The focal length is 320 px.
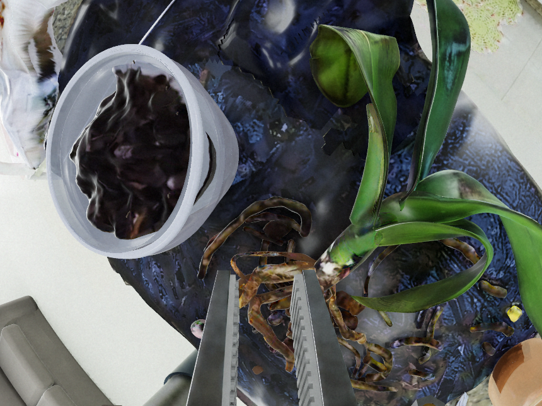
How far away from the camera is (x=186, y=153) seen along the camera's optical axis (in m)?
0.206

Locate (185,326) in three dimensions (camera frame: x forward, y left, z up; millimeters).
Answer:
(313, 90, -132)

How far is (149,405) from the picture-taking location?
52.5 cm

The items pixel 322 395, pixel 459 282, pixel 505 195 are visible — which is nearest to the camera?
pixel 322 395

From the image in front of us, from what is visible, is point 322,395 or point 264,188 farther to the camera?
point 264,188

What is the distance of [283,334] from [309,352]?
211 millimetres

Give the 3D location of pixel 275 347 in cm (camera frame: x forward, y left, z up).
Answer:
(19.3, -0.4, -9.4)

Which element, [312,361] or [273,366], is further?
[273,366]

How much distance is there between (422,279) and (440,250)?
2.9 centimetres

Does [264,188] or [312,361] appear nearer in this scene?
[312,361]

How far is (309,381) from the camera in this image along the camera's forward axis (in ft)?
0.256

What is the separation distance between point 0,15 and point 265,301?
13.90 inches

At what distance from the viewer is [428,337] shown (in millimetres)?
239

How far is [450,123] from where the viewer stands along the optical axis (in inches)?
8.84

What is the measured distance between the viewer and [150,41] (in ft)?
0.907

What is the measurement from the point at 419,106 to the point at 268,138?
131 millimetres

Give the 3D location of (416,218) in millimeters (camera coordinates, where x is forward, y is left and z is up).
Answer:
(192, -95, -10)

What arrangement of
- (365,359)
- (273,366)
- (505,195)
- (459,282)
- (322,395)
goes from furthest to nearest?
(273,366), (365,359), (505,195), (459,282), (322,395)

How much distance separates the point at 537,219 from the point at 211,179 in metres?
0.278

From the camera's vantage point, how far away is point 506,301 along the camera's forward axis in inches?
8.78

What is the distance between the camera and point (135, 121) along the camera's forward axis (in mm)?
194

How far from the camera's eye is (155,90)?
0.192m

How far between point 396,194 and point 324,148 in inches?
3.31
